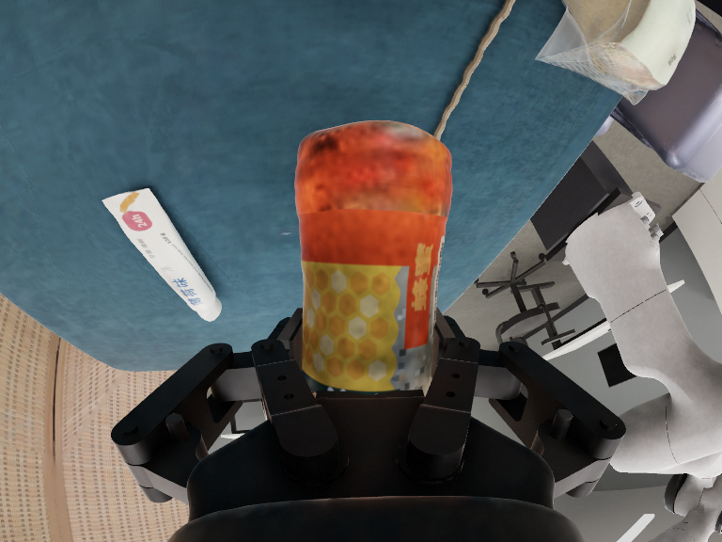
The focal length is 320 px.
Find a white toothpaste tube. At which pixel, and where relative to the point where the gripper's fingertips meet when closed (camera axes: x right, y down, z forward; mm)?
(153, 236), offset (-174, -56, 73)

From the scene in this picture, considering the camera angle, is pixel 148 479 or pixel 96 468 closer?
pixel 148 479

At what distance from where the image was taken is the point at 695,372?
0.750 ft

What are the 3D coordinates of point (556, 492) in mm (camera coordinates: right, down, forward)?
(49, 55, 56)

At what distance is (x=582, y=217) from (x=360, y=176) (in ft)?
1.385

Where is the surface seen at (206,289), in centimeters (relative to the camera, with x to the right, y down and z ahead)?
(-15.8, 1.9, 30.2)

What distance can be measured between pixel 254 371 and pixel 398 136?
0.096 metres

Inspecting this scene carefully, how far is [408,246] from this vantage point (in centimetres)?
11.0

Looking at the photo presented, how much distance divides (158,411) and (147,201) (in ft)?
0.640

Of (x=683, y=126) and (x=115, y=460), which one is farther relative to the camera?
(x=115, y=460)

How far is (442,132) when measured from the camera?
0.704 ft

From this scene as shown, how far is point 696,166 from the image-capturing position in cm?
25.1

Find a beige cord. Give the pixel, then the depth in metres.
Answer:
[488,37], 0.149 metres

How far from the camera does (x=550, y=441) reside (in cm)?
6.8

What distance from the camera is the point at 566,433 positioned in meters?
0.069

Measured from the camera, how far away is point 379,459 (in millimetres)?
62

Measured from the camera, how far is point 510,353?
103 mm

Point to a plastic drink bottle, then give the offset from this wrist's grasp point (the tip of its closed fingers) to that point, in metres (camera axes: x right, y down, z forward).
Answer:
(362, 347), offset (-0.002, -0.001, -0.043)

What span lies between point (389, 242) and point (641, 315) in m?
0.414

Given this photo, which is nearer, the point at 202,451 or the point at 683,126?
the point at 202,451
